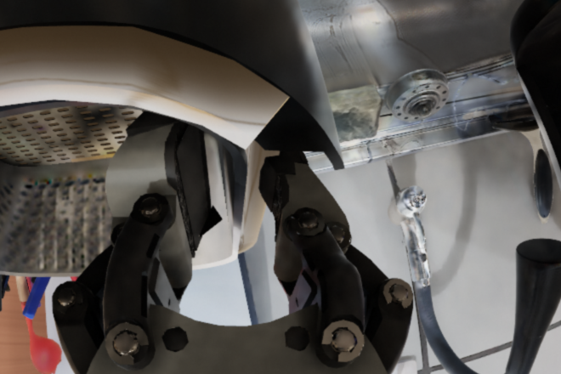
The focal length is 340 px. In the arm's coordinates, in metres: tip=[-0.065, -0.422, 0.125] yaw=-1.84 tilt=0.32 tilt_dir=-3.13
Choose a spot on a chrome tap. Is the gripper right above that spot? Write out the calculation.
Chrome tap: at (412, 201)
Where the gripper would land: (232, 79)
Error right in the picture ≈ 0.191 m
Error up in the picture ≈ -0.206 m
Picture right, in the arm's axes = (cos(yaw), sin(yaw)) = (cos(-1.84), sin(-1.84)) = (-0.266, -0.964)
Picture up, in the arm's axes = (-sin(yaw), cos(yaw)) = (0.964, -0.266)
Move = error right × picture right + error up × picture up = 0.191 × (-0.266, -0.964) + (-0.206) × (0.964, -0.266) = (-0.249, -0.129) m
Target = tip + move = (-0.065, -0.422) + (-0.249, -0.129) = (-0.314, -0.551) m
Distance to move = √((-0.249)² + (-0.129)²) = 0.280 m
Lined up (within 0.02 m)? 0.280 ≥ 0.02, so no
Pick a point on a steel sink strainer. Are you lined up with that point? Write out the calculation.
Steel sink strainer: at (422, 100)
Where the gripper would land: (232, 79)
Error right in the picture ≈ 0.212 m
Error up in the picture ≈ -0.156 m
Picture right, in the arm's axes = (cos(yaw), sin(yaw)) = (cos(-1.84), sin(-1.84)) = (-0.266, -0.964)
Picture up, in the arm's axes = (-sin(yaw), cos(yaw)) = (0.964, -0.266)
Move = error right × picture right + error up × picture up = 0.212 × (-0.266, -0.964) + (-0.156) × (0.964, -0.266) = (-0.207, -0.163) m
Target = tip + move = (-0.065, -0.422) + (-0.207, -0.163) = (-0.272, -0.585) m
Distance to move = √((-0.207)² + (-0.163)²) = 0.263 m
Lined up (within 0.02 m)? 0.263 ≥ 0.02, so no
